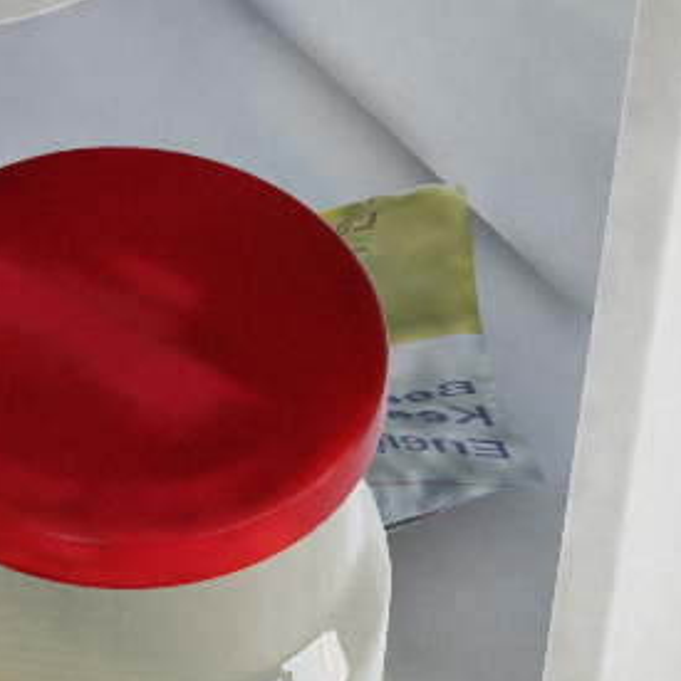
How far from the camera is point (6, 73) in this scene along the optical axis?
0.96 m

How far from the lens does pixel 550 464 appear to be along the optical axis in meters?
0.91

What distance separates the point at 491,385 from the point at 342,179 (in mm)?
89

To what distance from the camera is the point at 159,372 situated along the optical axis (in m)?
0.71

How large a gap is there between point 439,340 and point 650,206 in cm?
22.5

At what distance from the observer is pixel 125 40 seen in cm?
97.0

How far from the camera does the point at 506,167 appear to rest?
934 millimetres

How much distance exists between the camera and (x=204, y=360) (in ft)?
2.34

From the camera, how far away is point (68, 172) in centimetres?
73.2

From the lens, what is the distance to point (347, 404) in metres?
0.71

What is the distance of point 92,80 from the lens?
963 mm

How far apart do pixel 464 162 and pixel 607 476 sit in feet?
0.87

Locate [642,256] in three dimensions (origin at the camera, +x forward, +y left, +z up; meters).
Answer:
(0.653, -0.034, 0.010)

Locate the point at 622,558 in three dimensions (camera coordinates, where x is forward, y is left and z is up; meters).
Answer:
(0.692, -0.034, -0.026)

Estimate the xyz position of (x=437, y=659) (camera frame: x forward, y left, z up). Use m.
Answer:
(0.887, -0.015, -0.049)

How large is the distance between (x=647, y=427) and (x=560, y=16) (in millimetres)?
233

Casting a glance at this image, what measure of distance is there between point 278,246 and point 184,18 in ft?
0.83

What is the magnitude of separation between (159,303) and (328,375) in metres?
0.02
